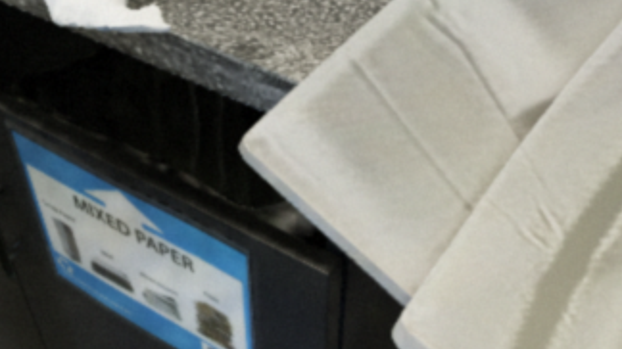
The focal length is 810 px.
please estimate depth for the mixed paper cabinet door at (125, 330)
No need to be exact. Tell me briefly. 0.89 metres or so.
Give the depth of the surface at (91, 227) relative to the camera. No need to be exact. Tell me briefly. Somewhere near 0.78 metres.
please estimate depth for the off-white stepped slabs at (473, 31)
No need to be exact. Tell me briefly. 0.43 metres, roughly.
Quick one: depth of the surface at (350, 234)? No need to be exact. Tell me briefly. 0.33 metres, roughly.
